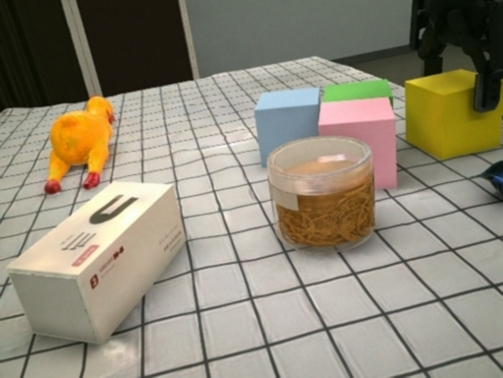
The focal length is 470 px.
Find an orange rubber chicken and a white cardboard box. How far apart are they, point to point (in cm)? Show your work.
Orange rubber chicken: at (69, 137), depth ≈ 61.0 cm
White cardboard box: at (72, 283), depth ≈ 29.2 cm
Offset in the image plane ≈ 17.5 cm
Depth offset = 61.0 − 29.2 = 31.8 cm
Distance = √(offset in the image plane² + depth offset²) = √(17.5² + 31.8²) = 36.3 cm
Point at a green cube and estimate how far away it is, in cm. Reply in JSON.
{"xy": [349, 92], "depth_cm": 51.8}
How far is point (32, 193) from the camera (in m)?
0.575
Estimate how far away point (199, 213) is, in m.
0.463
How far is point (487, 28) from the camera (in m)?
0.457
